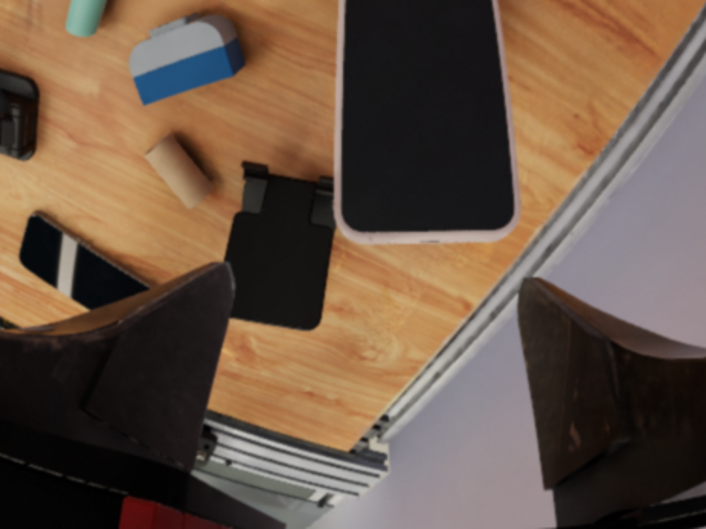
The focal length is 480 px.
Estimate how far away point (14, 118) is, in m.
0.260
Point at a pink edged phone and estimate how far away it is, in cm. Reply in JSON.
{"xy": [424, 90], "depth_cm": 19.6}
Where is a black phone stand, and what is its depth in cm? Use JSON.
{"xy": [275, 261], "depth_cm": 28.3}
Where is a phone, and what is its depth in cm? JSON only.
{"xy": [40, 241], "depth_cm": 33.5}
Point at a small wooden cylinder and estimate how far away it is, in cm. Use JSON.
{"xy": [166, 165], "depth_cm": 29.5}
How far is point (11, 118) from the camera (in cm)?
25.9
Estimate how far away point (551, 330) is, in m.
0.115
